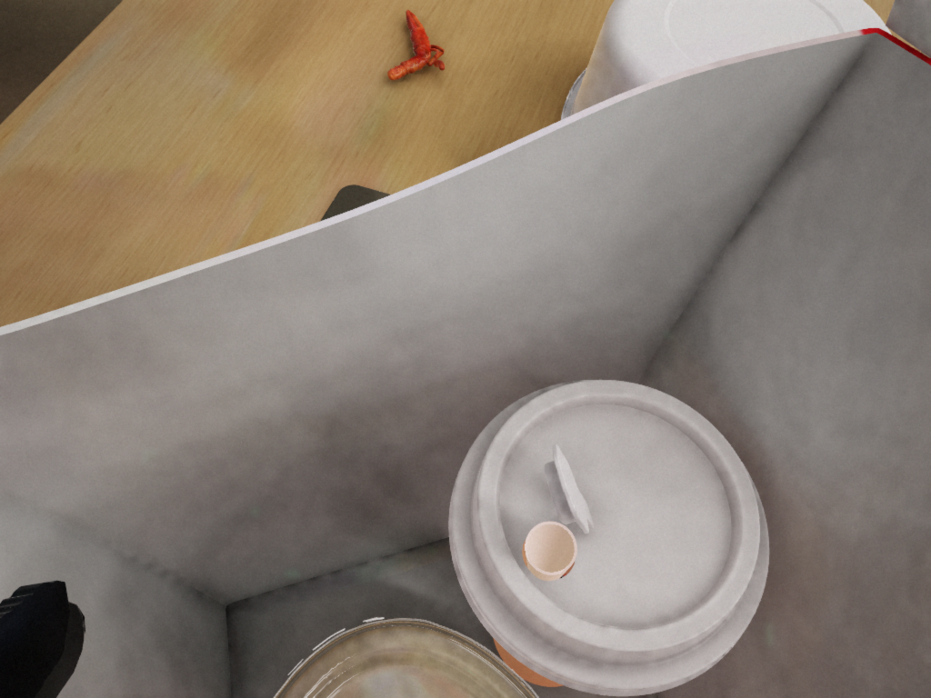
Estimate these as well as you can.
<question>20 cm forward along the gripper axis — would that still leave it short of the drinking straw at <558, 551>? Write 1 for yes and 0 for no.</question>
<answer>0</answer>
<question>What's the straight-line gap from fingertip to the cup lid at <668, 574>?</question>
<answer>12.1 cm</answer>
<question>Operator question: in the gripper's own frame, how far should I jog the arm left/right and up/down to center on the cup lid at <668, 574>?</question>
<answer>Right by 4.6 cm, down by 4.6 cm</answer>
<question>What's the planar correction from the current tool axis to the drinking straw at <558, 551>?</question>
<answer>Right by 2.0 cm, down by 4.8 cm</answer>
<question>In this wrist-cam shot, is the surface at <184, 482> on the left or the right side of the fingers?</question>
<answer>Left</answer>
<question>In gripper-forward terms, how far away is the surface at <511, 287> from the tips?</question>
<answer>11.4 cm</answer>
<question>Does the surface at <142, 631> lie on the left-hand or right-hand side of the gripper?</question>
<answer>Left</answer>
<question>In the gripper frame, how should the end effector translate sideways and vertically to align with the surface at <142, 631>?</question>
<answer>Left by 12.6 cm, down by 9.9 cm</answer>
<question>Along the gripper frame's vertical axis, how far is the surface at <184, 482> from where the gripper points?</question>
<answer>Down by 3.5 cm</answer>
